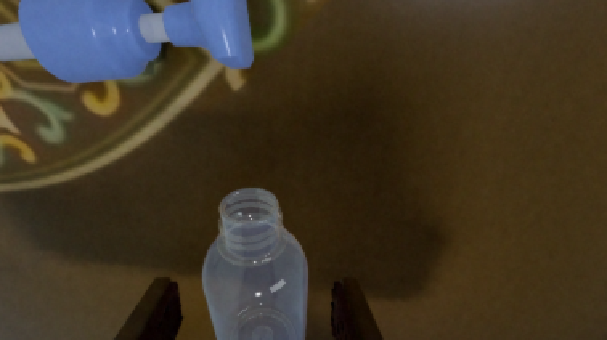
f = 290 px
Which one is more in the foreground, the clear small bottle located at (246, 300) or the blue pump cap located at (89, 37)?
The blue pump cap is nearer.
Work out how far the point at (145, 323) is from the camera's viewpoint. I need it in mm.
The point at (145, 323) sits about 72mm away.
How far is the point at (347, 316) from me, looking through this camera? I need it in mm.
79mm, roughly.
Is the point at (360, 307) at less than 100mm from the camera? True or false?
true
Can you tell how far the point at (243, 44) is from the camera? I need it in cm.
About 6.1cm from the camera.
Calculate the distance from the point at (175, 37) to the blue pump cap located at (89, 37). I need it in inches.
Roughly 0.7in in a straight line.
